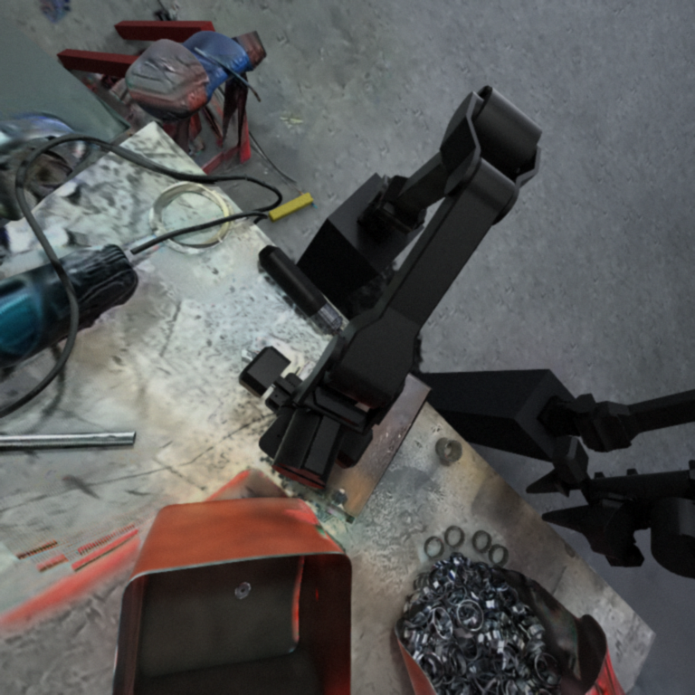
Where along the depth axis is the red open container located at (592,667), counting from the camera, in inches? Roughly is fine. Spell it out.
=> Twenty-four inches
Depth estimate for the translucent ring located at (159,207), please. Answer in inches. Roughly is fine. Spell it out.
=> Twenty-four inches
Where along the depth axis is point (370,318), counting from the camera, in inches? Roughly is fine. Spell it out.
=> Fourteen inches
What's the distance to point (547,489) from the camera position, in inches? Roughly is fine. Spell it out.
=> Twenty-three inches
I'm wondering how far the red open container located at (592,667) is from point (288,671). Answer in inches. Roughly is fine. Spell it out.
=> Eighteen inches
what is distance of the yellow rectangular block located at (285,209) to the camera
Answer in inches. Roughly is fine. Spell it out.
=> Fifty-one inches
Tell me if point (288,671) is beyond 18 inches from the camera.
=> Yes
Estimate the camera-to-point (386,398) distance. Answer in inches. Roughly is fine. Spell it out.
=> Fourteen inches
